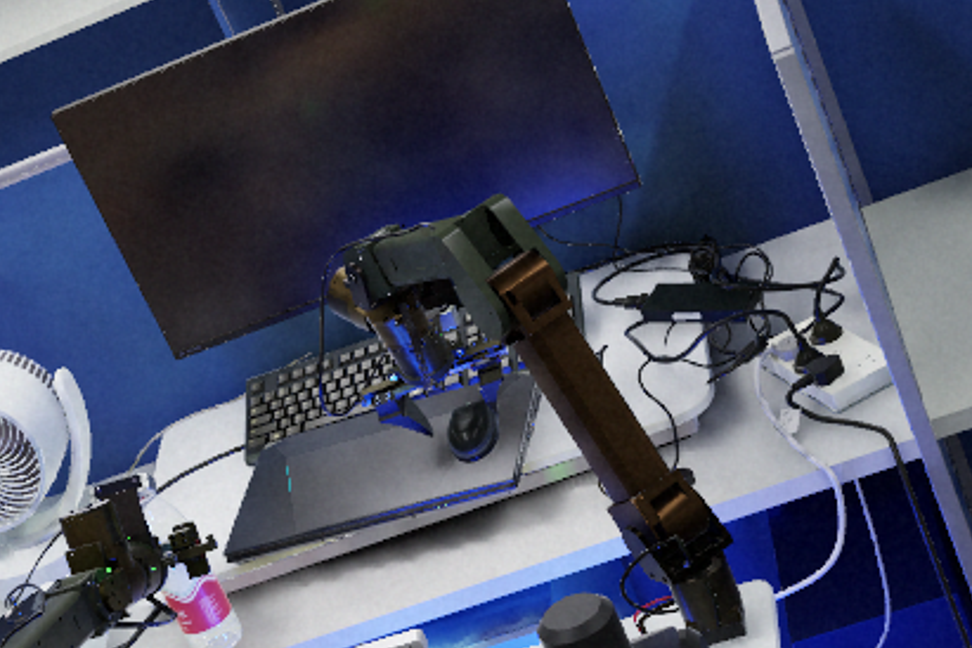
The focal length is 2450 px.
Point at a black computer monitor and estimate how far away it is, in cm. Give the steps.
Position in the image: (450, 117)
Edge pixels: (116, 241), (586, 49)
Size in pixels = sqrt((586 - 116)**2 + (241 - 49)**2) = 508 px
Actual size ~ 60.9 cm
Depth = focal length * actual size / size in pixels = 2450 * 60.9 / 508 = 293.7 cm
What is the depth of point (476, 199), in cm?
292.8
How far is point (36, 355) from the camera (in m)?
3.273
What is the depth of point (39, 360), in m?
3.276
